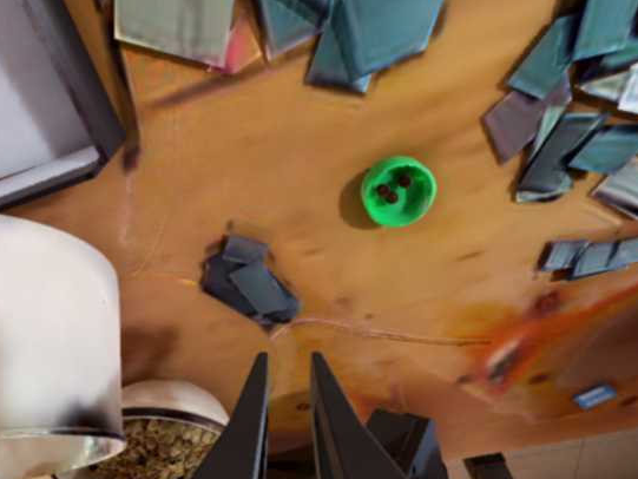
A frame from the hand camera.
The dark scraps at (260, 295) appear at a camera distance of eighteen centimetres.
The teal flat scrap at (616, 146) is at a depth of sixteen centimetres.
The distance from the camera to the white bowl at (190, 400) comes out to nineteen centimetres.
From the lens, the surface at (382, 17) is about thirteen centimetres away.
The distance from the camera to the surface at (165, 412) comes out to seventeen centimetres.
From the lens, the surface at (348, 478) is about seven centimetres away.
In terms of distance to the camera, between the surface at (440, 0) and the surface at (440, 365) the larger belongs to the surface at (440, 365).
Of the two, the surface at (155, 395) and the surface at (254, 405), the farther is the surface at (155, 395).
